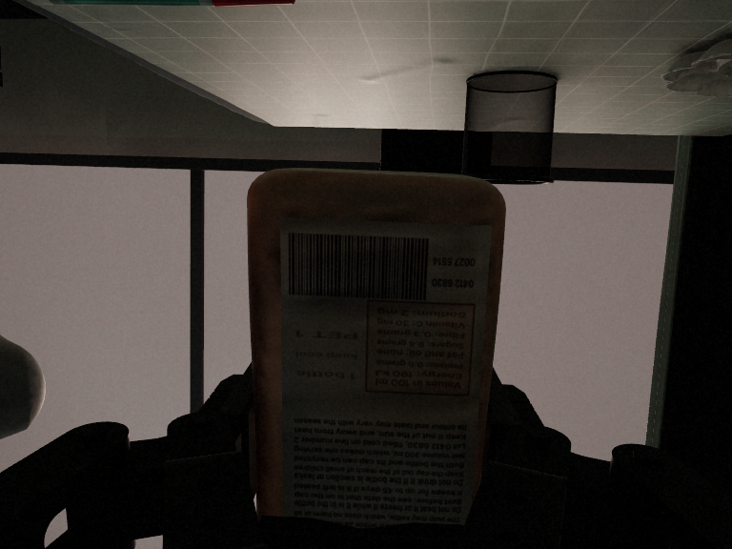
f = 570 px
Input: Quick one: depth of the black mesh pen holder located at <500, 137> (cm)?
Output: About 51.0cm.
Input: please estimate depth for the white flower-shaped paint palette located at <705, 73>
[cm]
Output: About 48.2cm.
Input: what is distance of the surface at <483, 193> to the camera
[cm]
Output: About 10.6cm.
